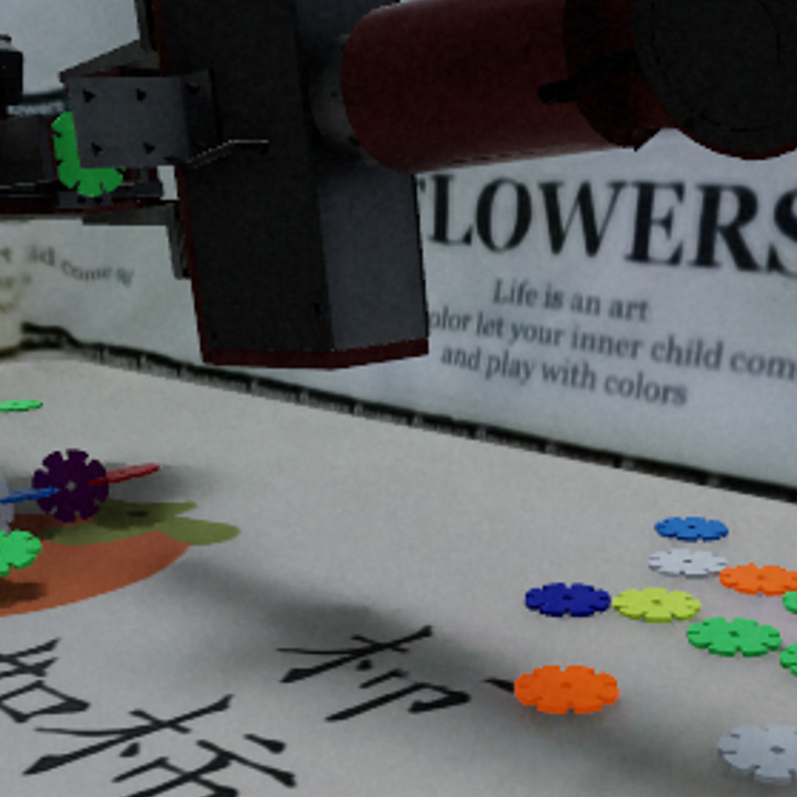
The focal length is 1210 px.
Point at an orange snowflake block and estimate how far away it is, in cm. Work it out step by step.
Location: (584, 692)
Endpoints: (514, 689), (619, 689)
Size in the image = 619 − 514 = 105 px
Actual size ≈ 3.3 cm
Depth = focal length × actual size / size in the image = 1210 × 3.3 / 105 = 38.0 cm
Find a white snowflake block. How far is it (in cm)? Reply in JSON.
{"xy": [772, 752], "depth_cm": 34.1}
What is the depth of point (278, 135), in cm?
36.8
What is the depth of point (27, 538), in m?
0.47
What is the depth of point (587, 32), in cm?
29.3
